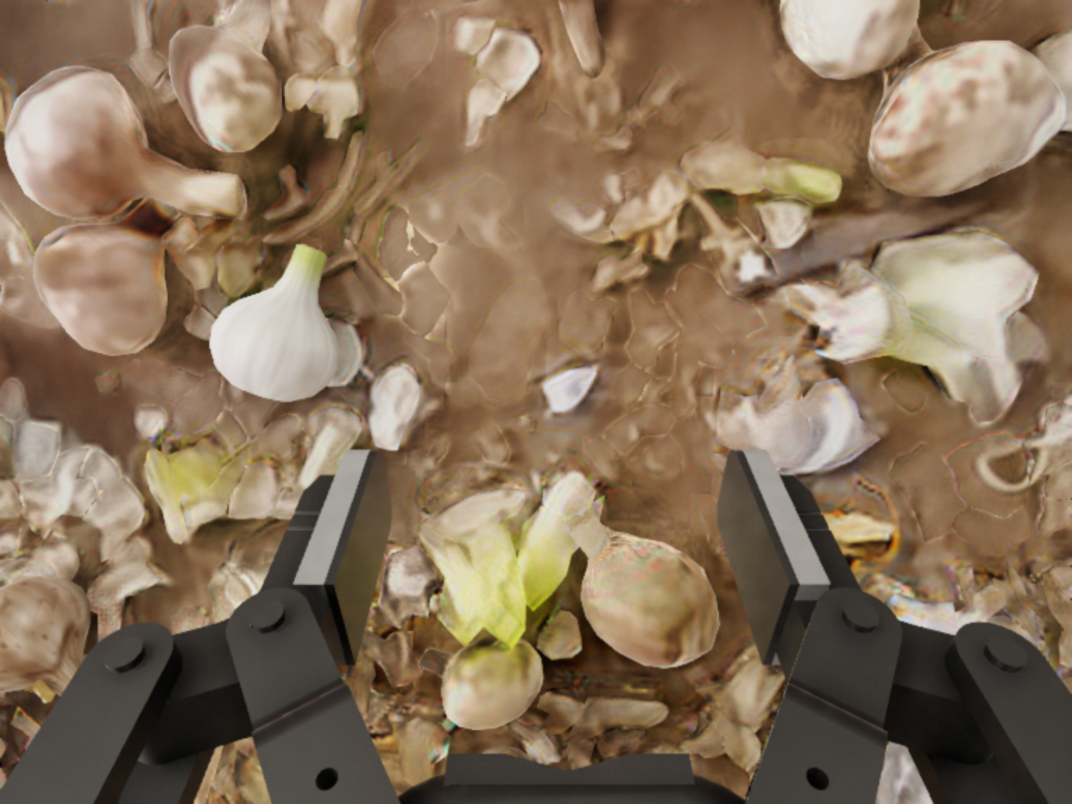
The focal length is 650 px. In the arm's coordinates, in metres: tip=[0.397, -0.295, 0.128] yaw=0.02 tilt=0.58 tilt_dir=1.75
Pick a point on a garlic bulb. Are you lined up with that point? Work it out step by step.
Garlic bulb: at (80, 176)
Going straight down, the gripper lands at: (578, 430)
Error right in the image ≈ -0.187 m
Error up in the image ≈ 0.098 m
Image right, in the arm's axes = (cos(yaw), sin(yaw)) = (cos(0.02), sin(0.02)) = (1.000, 0.020)
Image up, in the arm's axes = (-sin(yaw), cos(yaw)) = (-0.020, 1.000)
Move = error right × image right + error up × image up = -0.187 × (1.000, 0.020) + 0.098 × (-0.020, 1.000) = (-0.189, 0.094) m
Target = tip + move = (0.397, -0.295) + (-0.189, 0.094) = (0.208, -0.201) m
Distance to move = √((-0.189)² + 0.094²) = 0.211 m
Lined up (within 0.02 m)? 0.211 ≥ 0.02, so no
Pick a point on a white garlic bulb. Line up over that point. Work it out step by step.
White garlic bulb: at (282, 318)
Going straight down, the gripper lands at: (578, 430)
Error right in the image ≈ -0.108 m
Error up in the image ≈ 0.043 m
Image right, in the arm's axes = (cos(yaw), sin(yaw)) = (cos(0.02), sin(0.02)) = (1.000, 0.020)
Image up, in the arm's axes = (-sin(yaw), cos(yaw)) = (-0.020, 1.000)
Move = error right × image right + error up × image up = -0.108 × (1.000, 0.020) + 0.043 × (-0.020, 1.000) = (-0.109, 0.041) m
Target = tip + move = (0.397, -0.295) + (-0.109, 0.041) = (0.288, -0.254) m
Distance to move = √((-0.109)² + 0.041²) = 0.116 m
Lined up before moving (within 0.02 m)? 0.116 ≥ 0.02, so no
